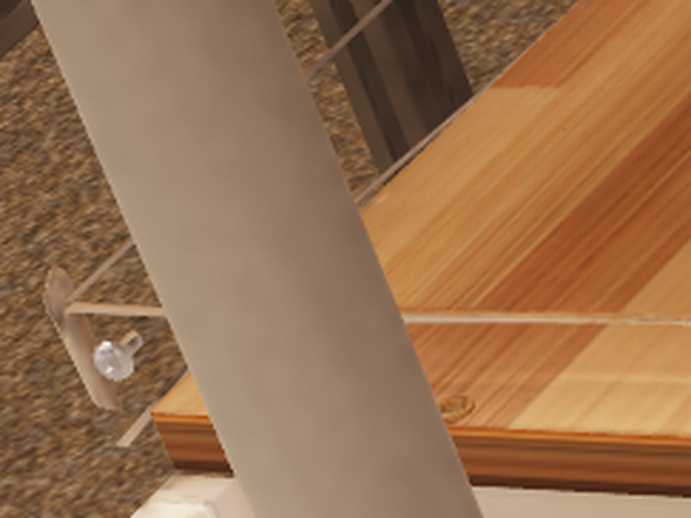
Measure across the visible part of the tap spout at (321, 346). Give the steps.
Real size ≈ 2.5 cm
Endpoints: (202, 398), (400, 313)
Size in pixels = √((400 − 202)² + (398 − 313)²) = 215 px
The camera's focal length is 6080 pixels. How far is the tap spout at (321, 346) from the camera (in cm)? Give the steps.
Distance from the camera = focal length × real size / size in pixels = 6080 × 2.5 / 215 = 70.7 cm
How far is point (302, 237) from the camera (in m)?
0.70
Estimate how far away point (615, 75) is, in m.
1.05
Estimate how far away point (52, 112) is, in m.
2.51
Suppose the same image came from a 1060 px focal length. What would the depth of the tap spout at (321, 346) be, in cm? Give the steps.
Distance from the camera = focal length × real size / size in pixels = 1060 × 2.5 / 215 = 12.3 cm
